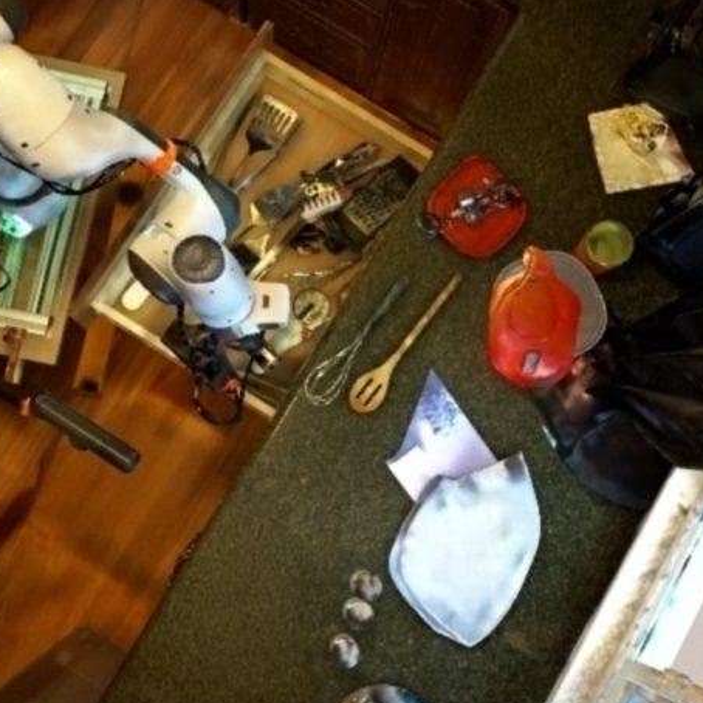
> How far apart are the spot at pixel (646, 387) and the flat white slab at pixel (486, 541) in real space, point to point?
The real-world distance between the spot at pixel (646, 387) and the flat white slab at pixel (486, 541) is approximately 1.2 ft.
> Depth reading at the red flat lid at pixel (460, 231)?
Along the camera's viewing axis, the red flat lid at pixel (460, 231) is 5.9 ft out.
> Which one is closer to the lens, the flat white slab at pixel (486, 541) or the spot at pixel (216, 220), in this image?
In the comparison between the flat white slab at pixel (486, 541) and the spot at pixel (216, 220), the closer to the camera is the spot at pixel (216, 220).
